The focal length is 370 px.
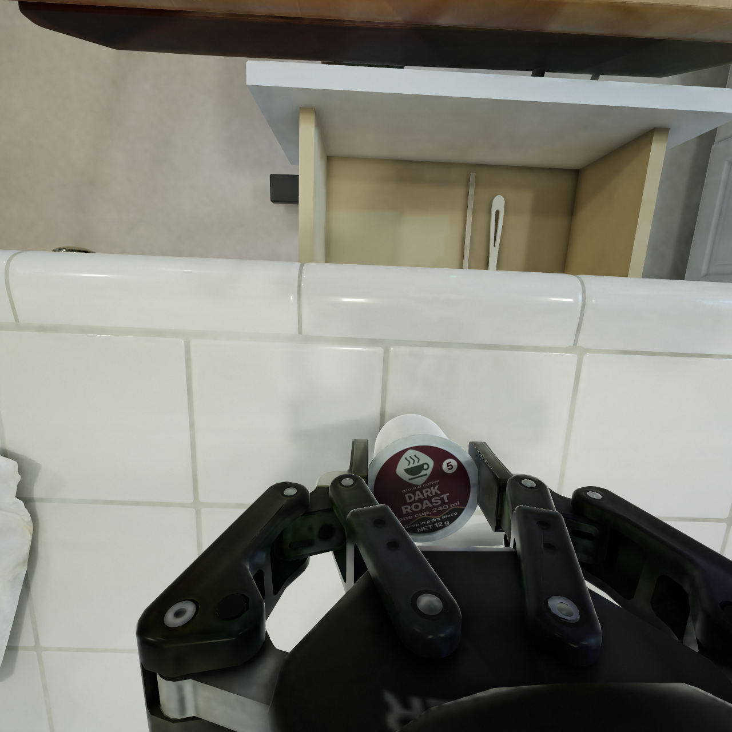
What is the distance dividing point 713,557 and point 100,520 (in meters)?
0.29

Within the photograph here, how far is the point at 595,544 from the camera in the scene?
0.374 ft

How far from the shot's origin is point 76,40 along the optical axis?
0.97 metres

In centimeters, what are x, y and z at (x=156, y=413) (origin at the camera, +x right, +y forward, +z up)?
(-12.2, 21.3, -2.8)

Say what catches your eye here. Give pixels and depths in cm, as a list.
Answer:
- white spoon (500,205): 36.5 cm

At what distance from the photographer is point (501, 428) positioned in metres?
0.22

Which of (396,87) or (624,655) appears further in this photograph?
(396,87)

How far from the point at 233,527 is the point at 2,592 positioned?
9.34 inches

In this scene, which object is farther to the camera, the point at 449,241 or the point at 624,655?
the point at 449,241

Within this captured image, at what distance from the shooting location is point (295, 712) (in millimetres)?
58

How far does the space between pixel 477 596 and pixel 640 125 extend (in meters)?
0.34

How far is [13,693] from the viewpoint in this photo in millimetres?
252

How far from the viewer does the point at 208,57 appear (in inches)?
38.73

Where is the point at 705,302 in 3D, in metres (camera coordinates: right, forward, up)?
(0.188, 0.202, 0.035)

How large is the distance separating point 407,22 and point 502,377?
0.828 ft

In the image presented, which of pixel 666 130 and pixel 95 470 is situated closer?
pixel 95 470

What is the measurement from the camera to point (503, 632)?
0.235 feet

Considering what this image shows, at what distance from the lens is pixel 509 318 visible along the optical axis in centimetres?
20.2
